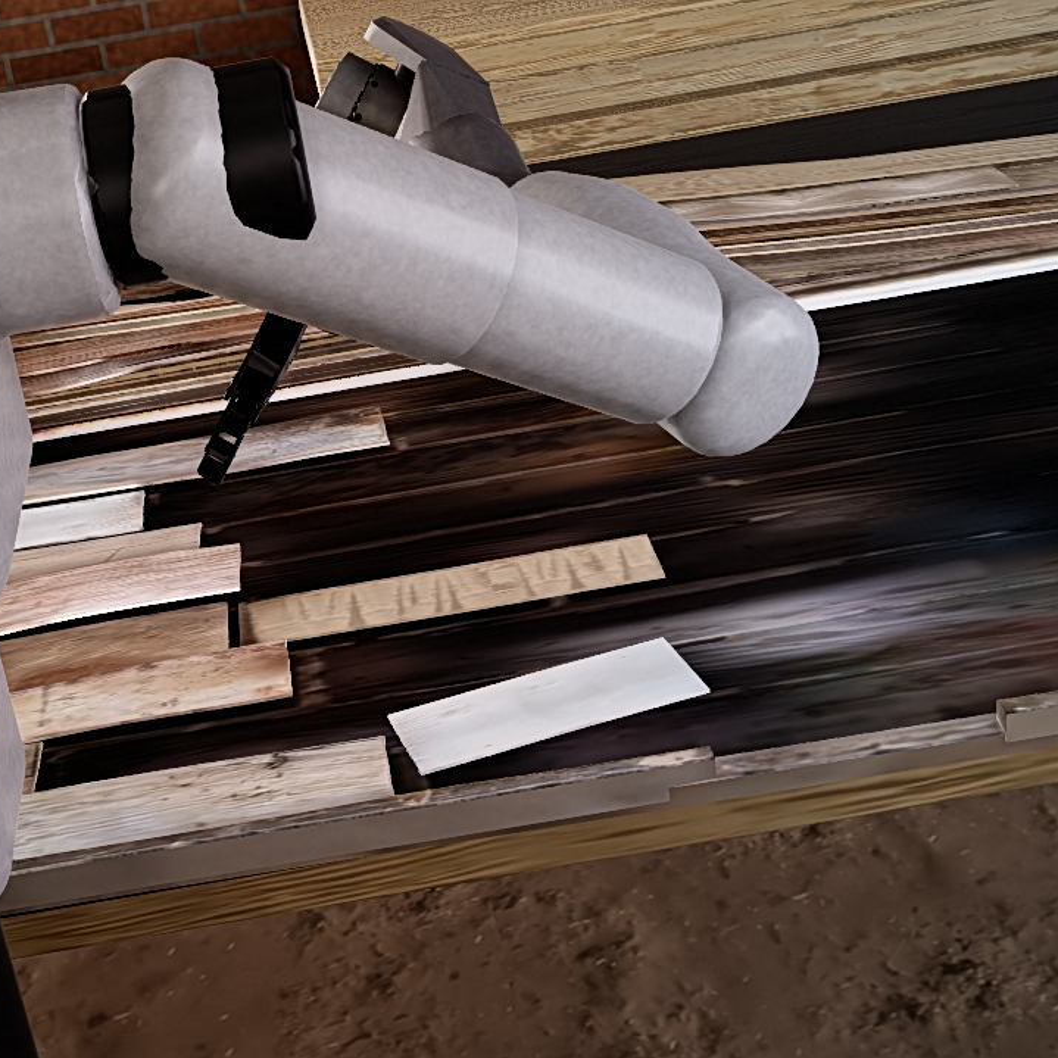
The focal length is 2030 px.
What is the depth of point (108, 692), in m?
1.347
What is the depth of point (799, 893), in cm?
238.5
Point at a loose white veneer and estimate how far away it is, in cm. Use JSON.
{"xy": [584, 692], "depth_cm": 126.5}
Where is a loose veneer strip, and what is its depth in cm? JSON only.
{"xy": [427, 595], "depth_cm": 141.1}
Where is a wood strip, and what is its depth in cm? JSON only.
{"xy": [100, 586], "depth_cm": 147.0}
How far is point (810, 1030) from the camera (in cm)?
217.5
